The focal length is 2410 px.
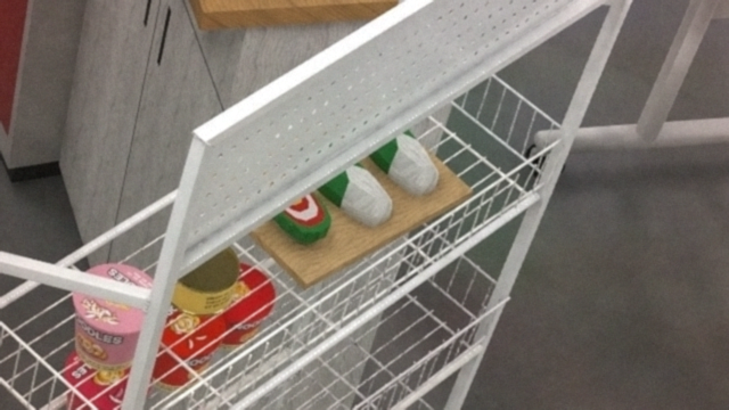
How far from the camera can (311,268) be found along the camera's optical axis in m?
2.508

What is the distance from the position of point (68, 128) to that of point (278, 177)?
1.508 meters

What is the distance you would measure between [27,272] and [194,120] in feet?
2.650

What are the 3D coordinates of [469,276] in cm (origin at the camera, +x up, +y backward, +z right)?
(-11.1, -375.0, 16.4)

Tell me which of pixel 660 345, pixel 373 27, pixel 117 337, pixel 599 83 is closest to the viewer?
pixel 373 27

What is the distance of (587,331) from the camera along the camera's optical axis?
3722 mm

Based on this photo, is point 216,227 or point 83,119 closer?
point 216,227

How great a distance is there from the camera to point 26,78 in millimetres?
3507

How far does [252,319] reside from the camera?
2730 millimetres

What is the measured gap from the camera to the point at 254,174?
6.707 ft

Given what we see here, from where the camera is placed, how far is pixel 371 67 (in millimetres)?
2091

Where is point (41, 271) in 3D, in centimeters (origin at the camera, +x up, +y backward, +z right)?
(-6.0, -214.9, -28.9)

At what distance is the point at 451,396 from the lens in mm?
2940

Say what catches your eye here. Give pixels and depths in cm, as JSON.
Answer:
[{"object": "white wire rack", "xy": [327, 66], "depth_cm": 197.4}]

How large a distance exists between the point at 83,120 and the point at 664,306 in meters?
0.979

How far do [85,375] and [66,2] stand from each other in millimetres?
952

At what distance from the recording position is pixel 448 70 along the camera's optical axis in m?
2.233

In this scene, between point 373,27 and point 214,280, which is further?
point 214,280
